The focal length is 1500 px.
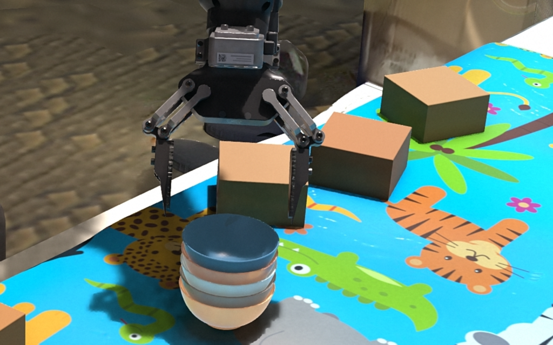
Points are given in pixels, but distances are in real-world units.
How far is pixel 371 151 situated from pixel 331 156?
0.126ft

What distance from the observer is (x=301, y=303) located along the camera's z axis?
4.191 ft

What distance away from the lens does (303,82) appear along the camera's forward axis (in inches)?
107.34

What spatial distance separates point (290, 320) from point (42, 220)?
1075mm

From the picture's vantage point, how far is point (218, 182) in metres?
1.386

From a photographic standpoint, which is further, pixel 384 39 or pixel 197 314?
pixel 384 39

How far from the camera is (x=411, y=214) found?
1436mm

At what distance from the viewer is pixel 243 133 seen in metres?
2.538

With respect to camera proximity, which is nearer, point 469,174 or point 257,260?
point 257,260

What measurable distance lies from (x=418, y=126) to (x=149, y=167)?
940mm

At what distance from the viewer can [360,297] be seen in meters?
1.293

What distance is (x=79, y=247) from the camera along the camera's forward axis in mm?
1338

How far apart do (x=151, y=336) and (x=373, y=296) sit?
0.204m

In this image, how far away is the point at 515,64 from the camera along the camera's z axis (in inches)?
70.80

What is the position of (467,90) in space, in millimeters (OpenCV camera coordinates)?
(204, -87, 1599)

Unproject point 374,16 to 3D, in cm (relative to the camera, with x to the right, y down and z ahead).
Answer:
(14.6, -23.2, 224.0)

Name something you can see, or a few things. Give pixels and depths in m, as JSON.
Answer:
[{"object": "brown box", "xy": [368, 146], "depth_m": 1.457}]

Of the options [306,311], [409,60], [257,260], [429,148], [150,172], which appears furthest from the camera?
[150,172]
